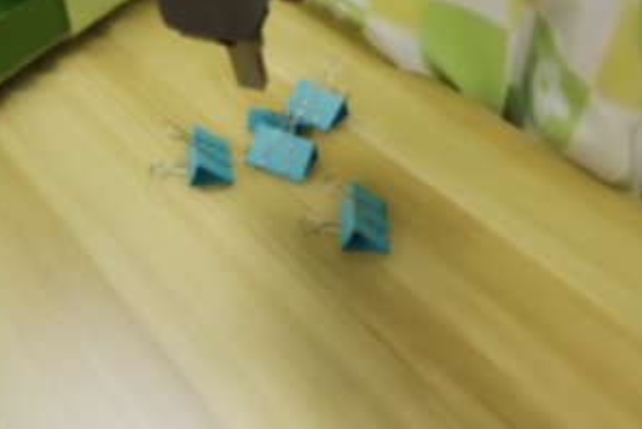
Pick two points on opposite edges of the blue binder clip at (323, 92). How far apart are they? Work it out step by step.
Real size ≈ 4.2 cm
Endpoints: (300, 79), (345, 105)
Apparent size = sqrt((345 - 300)^2 + (105 - 79)^2) = 52 px
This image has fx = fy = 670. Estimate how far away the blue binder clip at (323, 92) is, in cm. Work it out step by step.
Depth = focal length * real size / apparent size = 670 * 4.2 / 52 = 54.1 cm
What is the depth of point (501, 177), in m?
0.481
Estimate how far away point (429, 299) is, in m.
0.402
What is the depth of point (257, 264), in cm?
42.1
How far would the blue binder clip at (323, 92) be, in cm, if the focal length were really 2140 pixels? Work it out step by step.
Depth = focal length * real size / apparent size = 2140 * 4.2 / 52 = 172.8 cm
